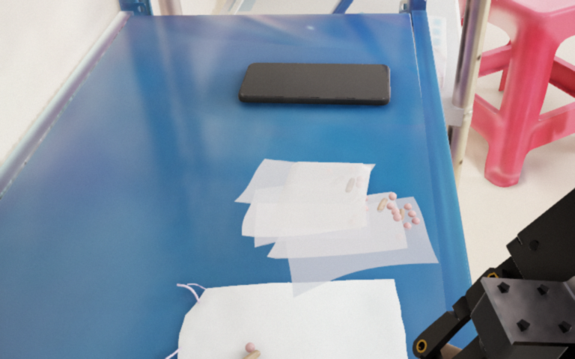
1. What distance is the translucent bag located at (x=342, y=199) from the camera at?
17.2 inches
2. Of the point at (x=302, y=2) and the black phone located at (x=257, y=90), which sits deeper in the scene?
the point at (x=302, y=2)
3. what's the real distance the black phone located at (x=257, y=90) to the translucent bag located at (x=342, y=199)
8.1 inches
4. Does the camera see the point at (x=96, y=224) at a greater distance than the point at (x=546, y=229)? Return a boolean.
true
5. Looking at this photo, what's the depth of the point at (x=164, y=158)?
20.9 inches
